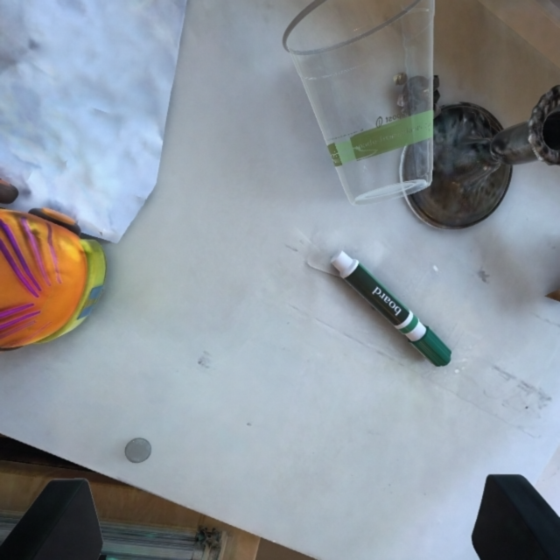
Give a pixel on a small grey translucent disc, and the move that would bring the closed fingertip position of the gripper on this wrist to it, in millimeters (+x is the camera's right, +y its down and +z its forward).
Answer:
[136,453], offset (-108, 82, 153)

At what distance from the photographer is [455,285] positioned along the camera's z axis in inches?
10.37

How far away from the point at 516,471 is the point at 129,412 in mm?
343

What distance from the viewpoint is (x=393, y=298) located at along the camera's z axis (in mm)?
240

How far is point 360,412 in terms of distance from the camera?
10.43 inches

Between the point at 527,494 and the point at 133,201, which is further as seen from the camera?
the point at 133,201

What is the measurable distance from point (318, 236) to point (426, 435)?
196 millimetres

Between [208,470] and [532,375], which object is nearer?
[208,470]

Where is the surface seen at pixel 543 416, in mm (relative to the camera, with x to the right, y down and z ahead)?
(239, 124, 289)

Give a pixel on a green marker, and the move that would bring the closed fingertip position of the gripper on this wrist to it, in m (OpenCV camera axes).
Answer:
[353,269], offset (0.052, -0.054, 0.150)

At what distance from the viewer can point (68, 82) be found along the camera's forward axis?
7.88 inches

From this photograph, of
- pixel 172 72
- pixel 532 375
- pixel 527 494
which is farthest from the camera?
pixel 532 375

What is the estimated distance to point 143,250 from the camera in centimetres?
22.9

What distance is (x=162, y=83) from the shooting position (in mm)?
216

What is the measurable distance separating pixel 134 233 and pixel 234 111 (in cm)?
11.2

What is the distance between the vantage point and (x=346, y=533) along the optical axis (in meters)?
0.276

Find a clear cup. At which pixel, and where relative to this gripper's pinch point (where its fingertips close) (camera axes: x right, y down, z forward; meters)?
(372, 113), offset (0.049, -0.138, 0.093)

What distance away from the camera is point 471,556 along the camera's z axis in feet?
0.970

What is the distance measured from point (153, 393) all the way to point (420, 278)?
228 mm

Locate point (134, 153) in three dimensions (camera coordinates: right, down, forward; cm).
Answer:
(-10.0, -8.7, 21.8)
